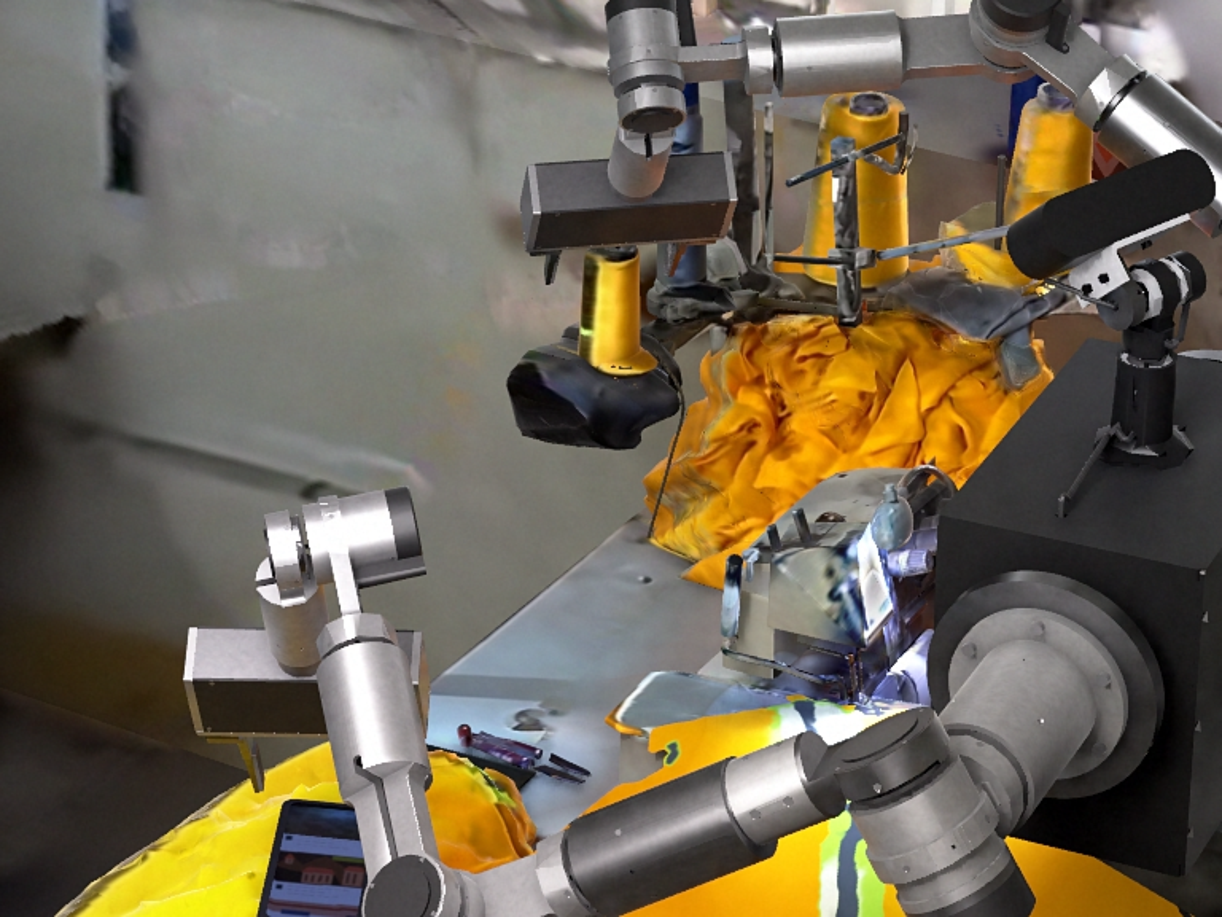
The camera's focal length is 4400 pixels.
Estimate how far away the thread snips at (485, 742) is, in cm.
375.6
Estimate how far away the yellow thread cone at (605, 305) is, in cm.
364.1
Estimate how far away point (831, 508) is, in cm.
352.6
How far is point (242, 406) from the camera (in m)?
4.69
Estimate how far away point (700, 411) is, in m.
3.85
